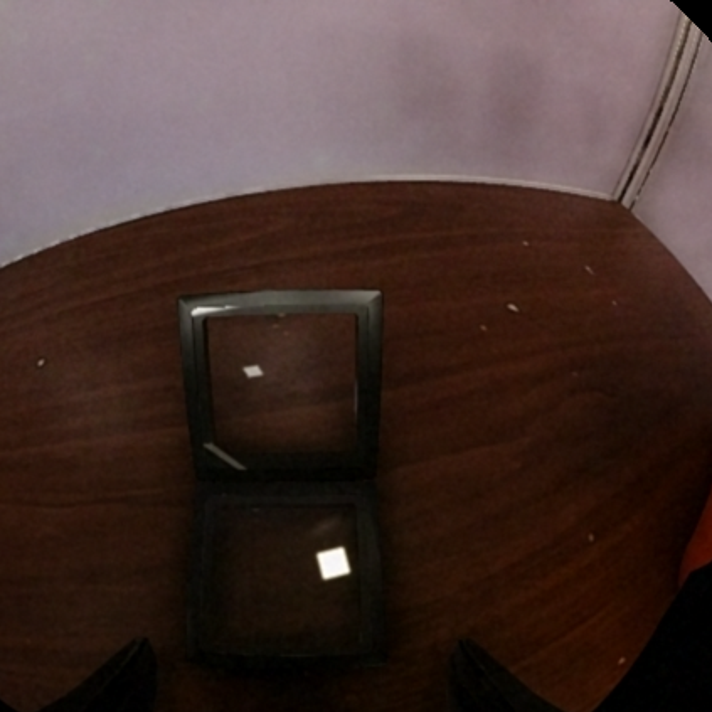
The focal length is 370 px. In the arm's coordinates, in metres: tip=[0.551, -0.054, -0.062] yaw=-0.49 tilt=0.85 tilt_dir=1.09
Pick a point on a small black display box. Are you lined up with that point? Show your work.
Small black display box: pixel (313, 389)
Going straight down, the gripper lands at: (303, 658)
Error right in the picture: about 0.003 m
Error up in the picture: about 0.088 m
Picture right, in the arm's axes = (cos(yaw), sin(yaw)) = (cos(-0.49), sin(-0.49)) = (0.882, -0.471)
Picture up, in the arm's axes = (-sin(yaw), cos(yaw)) = (0.471, 0.882)
Move = error right * picture right + error up * picture up = 0.003 * (0.882, -0.471) + 0.088 * (0.471, 0.882) = (0.044, 0.076) m
Target = tip + move = (0.551, -0.054) + (0.044, 0.076) = (0.595, 0.022) m
Length of the move = sqrt(0.044^2 + 0.076^2) = 0.088 m
Lined up (within 0.02 m)? 0.088 >= 0.02, so no
